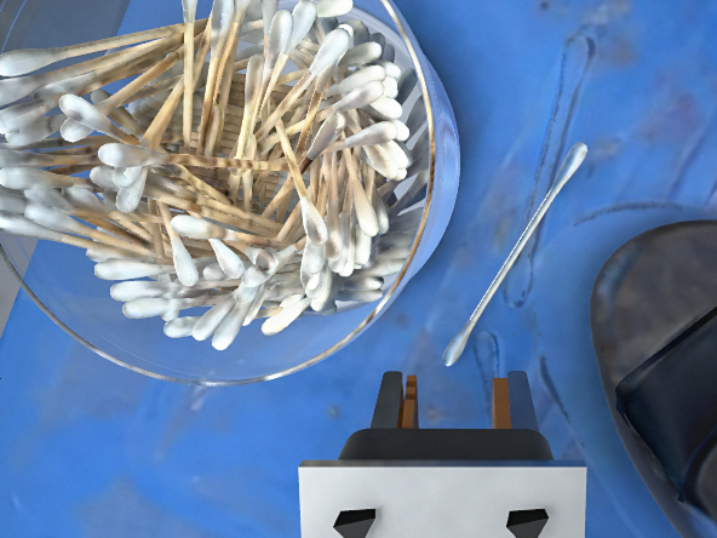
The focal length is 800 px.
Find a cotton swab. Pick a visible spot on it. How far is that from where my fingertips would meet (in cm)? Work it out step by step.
Where the fingertips would meet: pixel (455, 402), depth ≈ 17.2 cm
Cotton swab: pixel (566, 167), depth ≈ 21.2 cm
Ahead = object depth - fingertip depth = 21.2 - 17.2 = 4.0 cm
Right of the fingertips ≈ 2.9 cm
Down from the fingertips ≈ -5.9 cm
Straight-line distance = √(ahead² + right² + down²) = √(4.0² + 2.9² + (-5.9)²) = 7.7 cm
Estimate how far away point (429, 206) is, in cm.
14.8
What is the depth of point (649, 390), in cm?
19.0
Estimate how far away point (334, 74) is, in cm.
18.1
